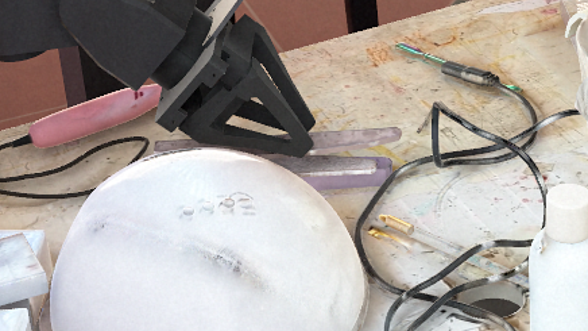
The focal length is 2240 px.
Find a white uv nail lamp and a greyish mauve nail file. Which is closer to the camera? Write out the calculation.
White uv nail lamp: pixel (266, 306), depth ≈ 133.5 cm
Greyish mauve nail file: pixel (370, 139), depth ≈ 152.9 cm
Depths: 133.5 < 152.9
Answer: white uv nail lamp
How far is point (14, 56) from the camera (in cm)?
148.6
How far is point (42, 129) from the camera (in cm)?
160.9
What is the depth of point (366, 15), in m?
2.640
